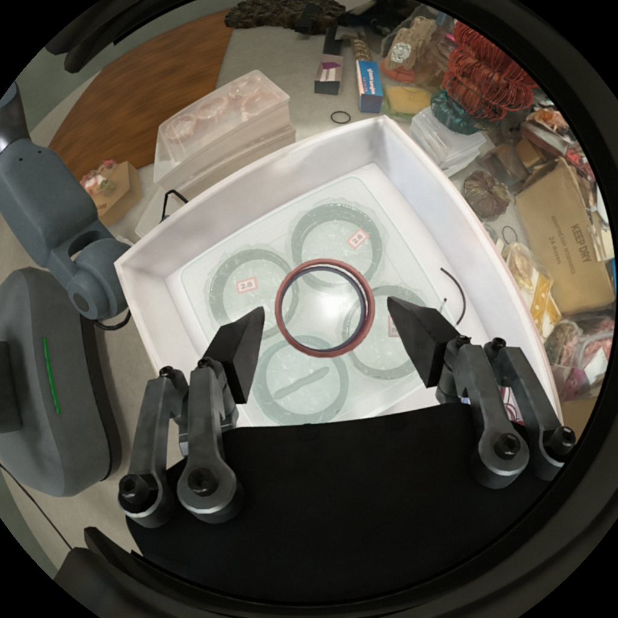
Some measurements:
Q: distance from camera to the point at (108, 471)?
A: Its depth is about 41.2 cm.
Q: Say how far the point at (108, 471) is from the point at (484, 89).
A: I'd say 112.4 cm.
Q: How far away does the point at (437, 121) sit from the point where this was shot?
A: Somewhere near 43.1 cm.
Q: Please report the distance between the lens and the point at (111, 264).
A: About 21.7 cm.
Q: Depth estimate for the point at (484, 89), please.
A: Approximately 24.4 cm.
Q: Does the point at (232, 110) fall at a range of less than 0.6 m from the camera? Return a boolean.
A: true
